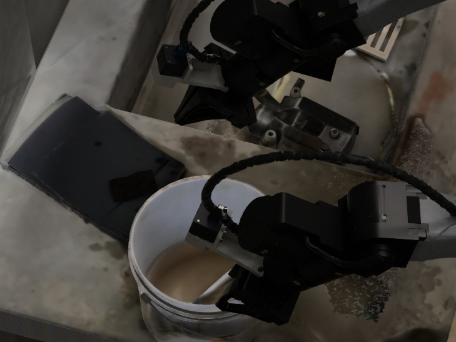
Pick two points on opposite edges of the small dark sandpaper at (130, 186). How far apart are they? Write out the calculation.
Real size ≈ 5.9 cm
Endpoints: (111, 191), (155, 180)
Apparent size = sqrt((155 - 111)^2 + (191 - 180)^2) = 45 px
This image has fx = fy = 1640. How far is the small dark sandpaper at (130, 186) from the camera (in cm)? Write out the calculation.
Distance from the camera = focal length * real size / apparent size = 1640 * 5.9 / 45 = 215.0 cm
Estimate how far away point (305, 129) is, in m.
2.40
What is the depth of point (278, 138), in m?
2.39
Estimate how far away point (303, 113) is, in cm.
239.0
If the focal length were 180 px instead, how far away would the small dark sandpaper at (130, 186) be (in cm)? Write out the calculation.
Distance from the camera = focal length * real size / apparent size = 180 * 5.9 / 45 = 23.6 cm
